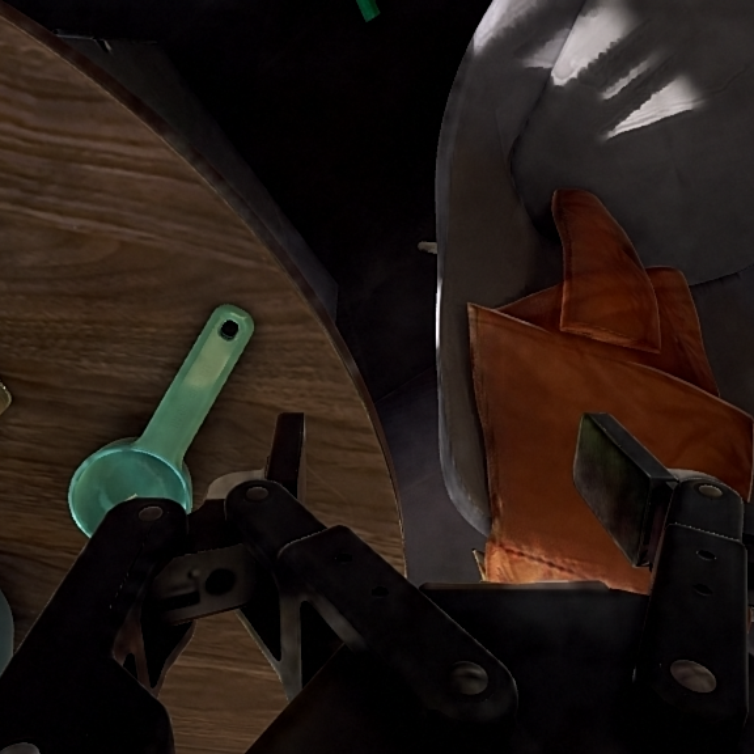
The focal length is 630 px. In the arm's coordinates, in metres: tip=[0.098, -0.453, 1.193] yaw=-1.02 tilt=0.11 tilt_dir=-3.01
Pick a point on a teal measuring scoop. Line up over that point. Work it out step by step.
Teal measuring scoop: at (208, 369)
Spot straight below the gripper: (372, 110)
Gap right in the picture ~ -0.096 m
Gap up in the picture ~ -0.050 m
Picture right, in the arm's axes = (cos(yaw), sin(yaw)) = (cos(-1.02), sin(-1.02)) = (0.523, -0.852)
Picture up, in the arm's axes = (-sin(yaw), cos(yaw)) = (0.852, 0.523)
Move = gap right * picture right + gap up * picture up = -0.096 * (0.523, -0.852) + (-0.050) * (0.852, 0.523) = (-0.093, 0.056) m
Target = tip + move = (0.098, -0.453) + (-0.093, 0.056) = (0.005, -0.397) m
Length of the move = sqrt((-0.093)**2 + 0.056**2) = 0.109 m
Lined up to begin with (within 0.02 m)? 0.109 >= 0.02, so no
